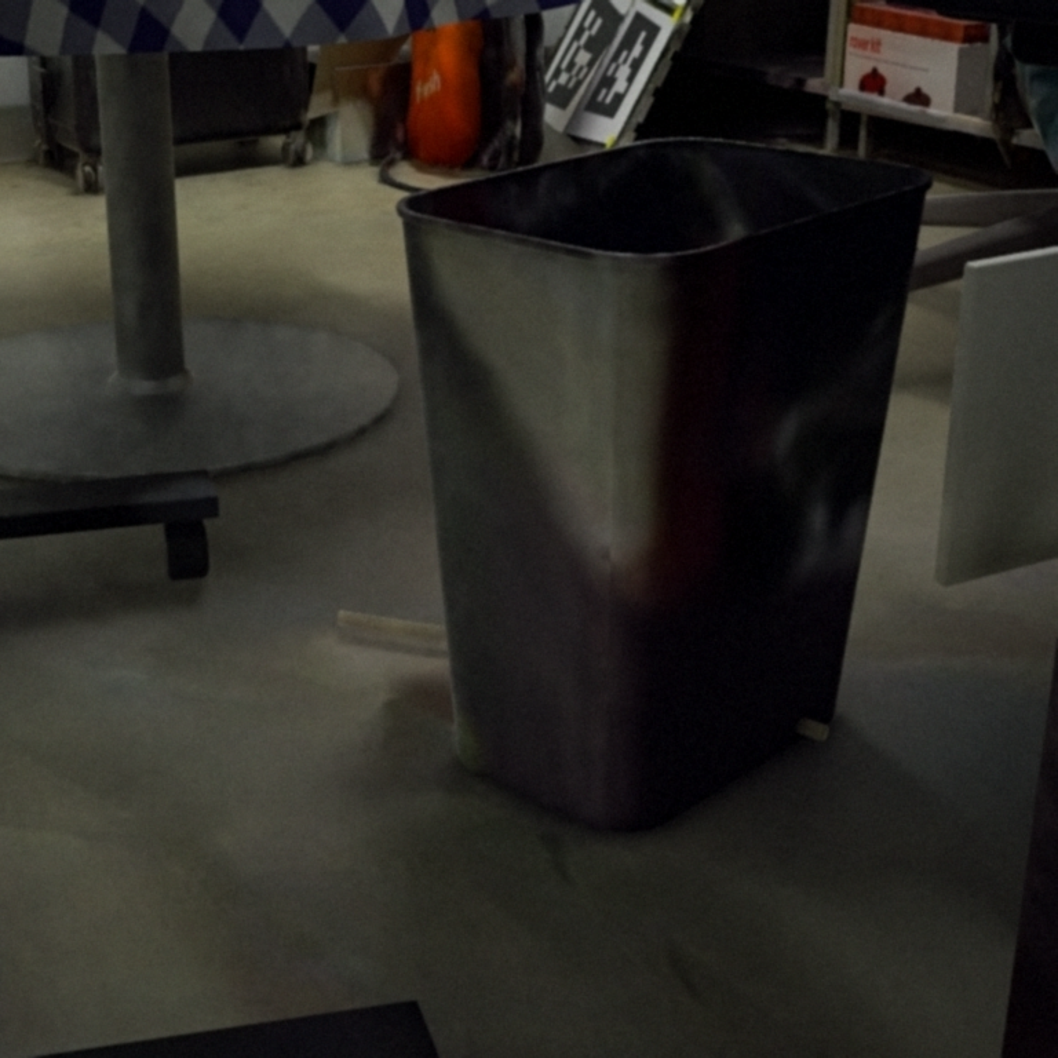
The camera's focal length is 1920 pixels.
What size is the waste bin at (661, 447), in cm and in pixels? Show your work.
Actual size ≈ 48.1 cm
Edge pixels: (658, 139), (731, 782)
Apparent size = √((731 − 658)² + (782 − 139)²) = 647 px
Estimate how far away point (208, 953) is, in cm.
118.3
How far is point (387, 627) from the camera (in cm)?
156.3
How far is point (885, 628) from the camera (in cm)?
157.3
